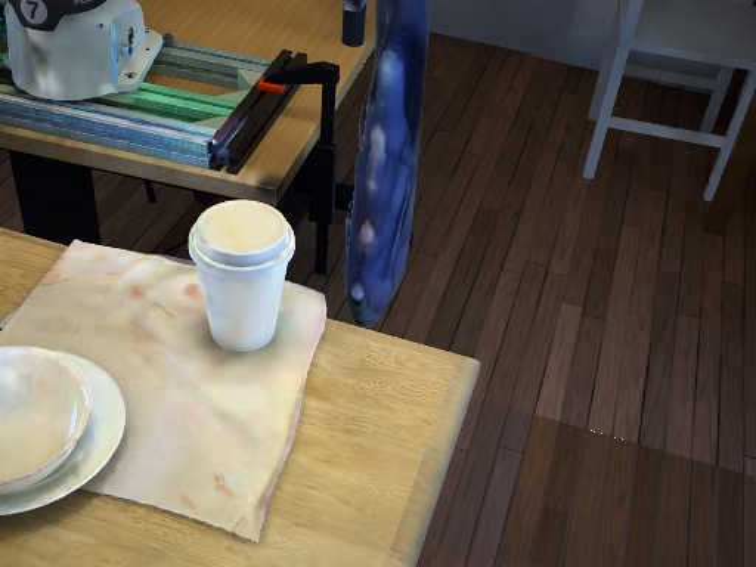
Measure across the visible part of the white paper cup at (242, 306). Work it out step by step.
Actual size: about 6.4 cm
Edge pixels: (205, 308), (278, 306)
Size in the image = sqrt((278 - 205)^2 + (308 - 306)^2) = 73 px
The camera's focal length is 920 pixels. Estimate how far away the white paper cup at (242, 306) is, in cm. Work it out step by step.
Depth = focal length * actual size / size in the image = 920 * 6.4 / 73 = 80.7 cm
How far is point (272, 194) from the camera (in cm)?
111.7
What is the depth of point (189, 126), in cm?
113.4
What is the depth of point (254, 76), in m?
1.251
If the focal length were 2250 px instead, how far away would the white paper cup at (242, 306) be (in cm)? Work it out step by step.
Depth = focal length * actual size / size in the image = 2250 * 6.4 / 73 = 197.3 cm
